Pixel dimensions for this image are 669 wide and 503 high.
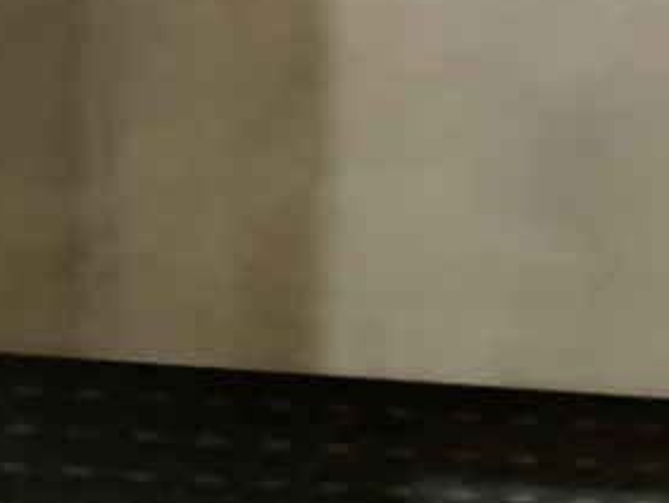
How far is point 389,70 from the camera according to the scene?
131.7cm

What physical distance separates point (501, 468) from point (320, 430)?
0.083 metres

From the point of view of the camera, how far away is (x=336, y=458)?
59.30 inches

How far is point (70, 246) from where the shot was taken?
138.7 centimetres

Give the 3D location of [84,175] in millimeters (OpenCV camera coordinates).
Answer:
(-99, -30, 1362)

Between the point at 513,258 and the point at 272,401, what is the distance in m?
0.198

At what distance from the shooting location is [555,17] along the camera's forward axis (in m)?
1.295

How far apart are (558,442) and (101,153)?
0.919ft

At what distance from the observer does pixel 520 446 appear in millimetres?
1515

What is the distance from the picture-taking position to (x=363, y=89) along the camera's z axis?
1.324m

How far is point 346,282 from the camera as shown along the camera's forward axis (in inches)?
54.70

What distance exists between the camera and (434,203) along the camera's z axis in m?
1.359

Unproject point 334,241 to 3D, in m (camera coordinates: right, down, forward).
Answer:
(0.000, -0.004, 1.376)

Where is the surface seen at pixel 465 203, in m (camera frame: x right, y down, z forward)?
(0.052, -0.019, 1.358)

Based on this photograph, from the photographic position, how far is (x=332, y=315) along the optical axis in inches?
55.19
